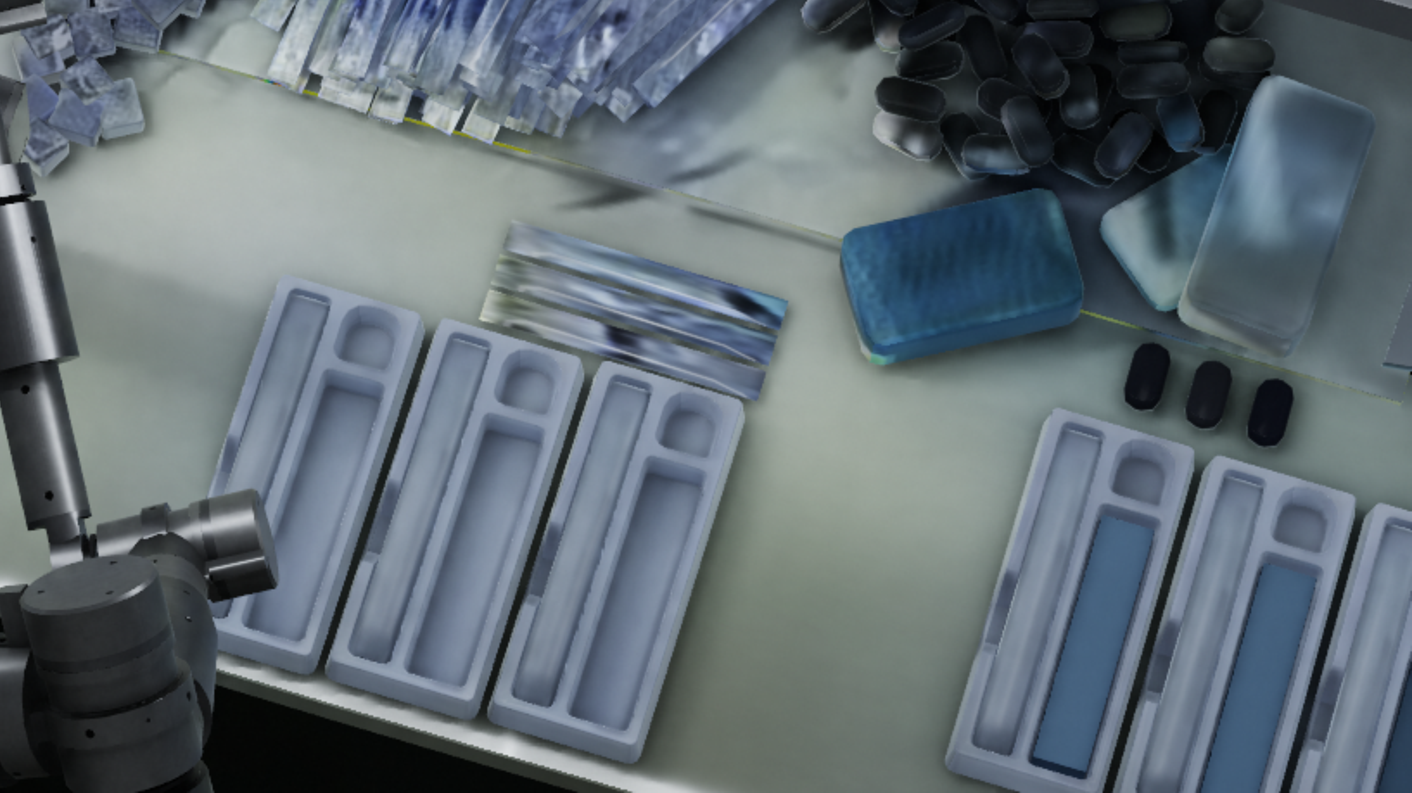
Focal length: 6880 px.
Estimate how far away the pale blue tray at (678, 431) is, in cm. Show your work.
Actual size: about 24.4 cm
Edge pixels: (560, 744), (674, 380)
Size in the image = sqrt((674 - 560)^2 + (744 - 380)^2) = 381 px
Distance = focal length * actual size / size in the image = 6880 * 24.4 / 381 = 440.6 cm
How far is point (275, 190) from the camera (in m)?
4.35
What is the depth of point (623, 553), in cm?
426.3
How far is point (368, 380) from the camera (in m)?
4.28
